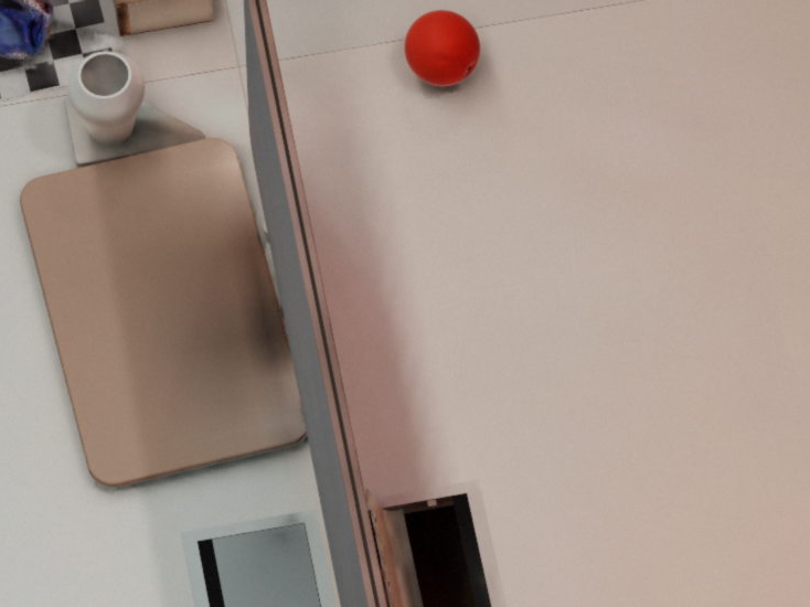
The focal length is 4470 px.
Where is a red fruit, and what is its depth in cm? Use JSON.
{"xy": [445, 48], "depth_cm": 450.8}
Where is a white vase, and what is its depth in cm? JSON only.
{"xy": [107, 78], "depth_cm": 451.1}
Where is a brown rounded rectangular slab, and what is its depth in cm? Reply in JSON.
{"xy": [209, 319], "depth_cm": 445.2}
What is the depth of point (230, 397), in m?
4.420
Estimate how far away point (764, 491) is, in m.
4.401
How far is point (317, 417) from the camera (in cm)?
421.9
